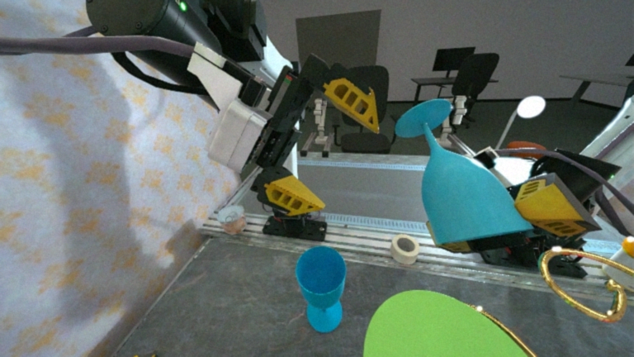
Q1. Report the depth value at the light blue wine glass @ (x=458, y=181). (Unit: mm)
A1. 191 millimetres

Q2. quick check: the wine glass rack @ (x=620, y=303) or point (x=82, y=6) closer to cam?
A2. The wine glass rack @ (x=620, y=303)

Q3. Work out how far point (x=48, y=285) is from the camera's viewpoint. (Unit: mm)
A3. 315 millimetres

Q4. How far do you reckon the wine glass rack @ (x=620, y=303) is from point (x=82, y=6) (mm)?
A4. 734 millimetres

Q5. Tell me how far into the scene point (x=361, y=92) sits, measured from the camera. (Unit: mm)
A5. 158 millimetres

Q6. For this image, determine the depth of point (x=216, y=138). (Unit: mm)
A6. 111 millimetres

Q7. camera to point (x=89, y=226) distance pls
(Unit: mm)
A7. 361 millimetres

